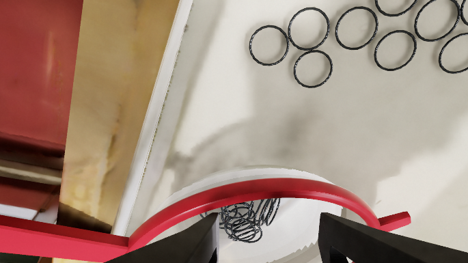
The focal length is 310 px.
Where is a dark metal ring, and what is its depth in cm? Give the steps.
Location: (289, 26)
Endpoints: (308, 7), (308, 50)
Span in pixels = 50 - 7 = 43 px
Actual span: about 1.9 cm
Depth = focal length * actual span / span in pixels = 310 * 1.9 / 43 = 13.7 cm
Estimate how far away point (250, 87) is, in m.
0.160
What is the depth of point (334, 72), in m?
0.153
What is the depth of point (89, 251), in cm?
12.6
